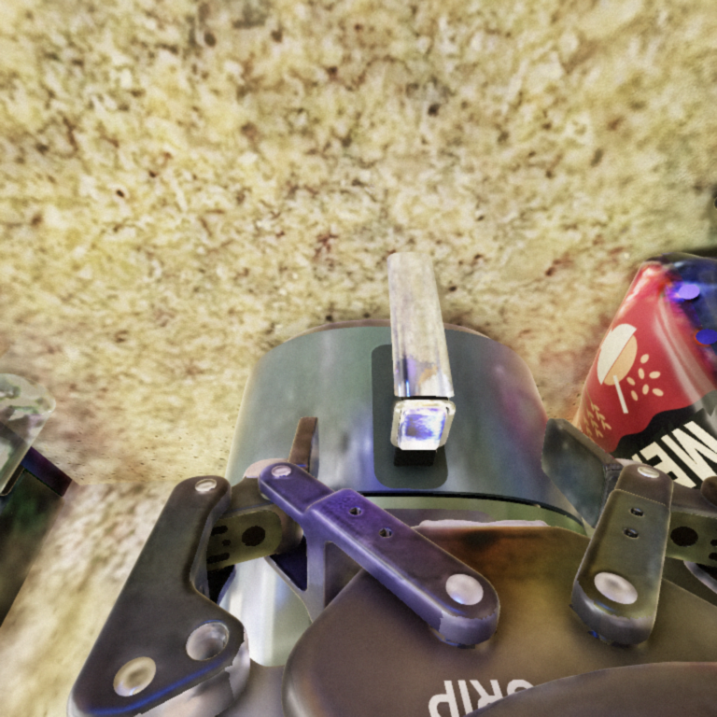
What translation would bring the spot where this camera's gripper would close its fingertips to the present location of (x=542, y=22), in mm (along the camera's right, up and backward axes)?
(71, 207, -50)

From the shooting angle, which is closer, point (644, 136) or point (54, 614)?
point (644, 136)

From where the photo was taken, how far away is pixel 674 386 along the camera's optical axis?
0.291m

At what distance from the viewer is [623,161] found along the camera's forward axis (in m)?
0.272

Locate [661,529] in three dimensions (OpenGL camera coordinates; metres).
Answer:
(0.062, -0.035, -0.084)

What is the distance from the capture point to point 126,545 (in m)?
0.521

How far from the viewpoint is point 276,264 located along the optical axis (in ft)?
1.079

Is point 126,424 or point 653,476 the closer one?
point 653,476

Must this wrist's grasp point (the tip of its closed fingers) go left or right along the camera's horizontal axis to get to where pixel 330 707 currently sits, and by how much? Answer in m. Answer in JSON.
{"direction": "left", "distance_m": 0.032}

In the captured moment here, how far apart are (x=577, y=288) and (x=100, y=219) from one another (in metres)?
0.376

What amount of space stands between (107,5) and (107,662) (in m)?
0.293

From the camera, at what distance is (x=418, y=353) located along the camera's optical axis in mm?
216

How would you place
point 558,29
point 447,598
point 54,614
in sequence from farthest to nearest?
point 54,614 > point 558,29 > point 447,598

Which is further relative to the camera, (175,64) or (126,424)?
(126,424)

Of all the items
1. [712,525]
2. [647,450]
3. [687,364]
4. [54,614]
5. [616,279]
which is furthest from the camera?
[54,614]

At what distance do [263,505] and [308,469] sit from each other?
0.058ft

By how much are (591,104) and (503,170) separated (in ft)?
0.190

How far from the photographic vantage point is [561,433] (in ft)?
0.477

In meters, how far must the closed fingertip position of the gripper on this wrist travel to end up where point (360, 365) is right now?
0.142

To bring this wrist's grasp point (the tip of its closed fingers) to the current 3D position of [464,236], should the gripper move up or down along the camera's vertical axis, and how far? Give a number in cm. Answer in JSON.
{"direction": "up", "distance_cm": 11.9}

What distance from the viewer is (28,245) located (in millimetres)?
317

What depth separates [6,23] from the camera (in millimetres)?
222

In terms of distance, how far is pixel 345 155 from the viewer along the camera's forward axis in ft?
0.885

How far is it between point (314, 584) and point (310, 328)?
295 millimetres

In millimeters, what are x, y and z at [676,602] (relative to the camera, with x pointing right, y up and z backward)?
(57, -44, -74)

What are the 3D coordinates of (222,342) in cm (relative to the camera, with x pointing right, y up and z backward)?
(-12.8, 1.5, -39.0)

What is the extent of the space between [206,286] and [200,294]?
0.46 inches
